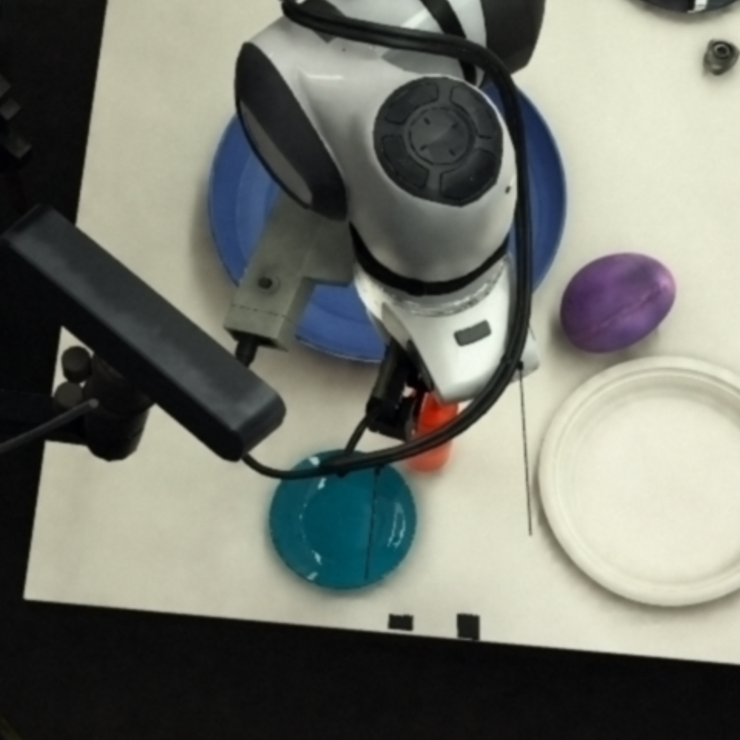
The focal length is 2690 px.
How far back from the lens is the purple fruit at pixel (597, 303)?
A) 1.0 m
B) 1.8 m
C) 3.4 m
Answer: B
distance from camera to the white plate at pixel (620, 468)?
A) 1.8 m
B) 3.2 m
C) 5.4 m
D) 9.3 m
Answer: A
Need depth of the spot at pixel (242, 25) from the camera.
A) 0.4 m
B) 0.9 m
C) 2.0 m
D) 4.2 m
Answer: C
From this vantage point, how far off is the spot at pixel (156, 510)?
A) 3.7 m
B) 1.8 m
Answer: B
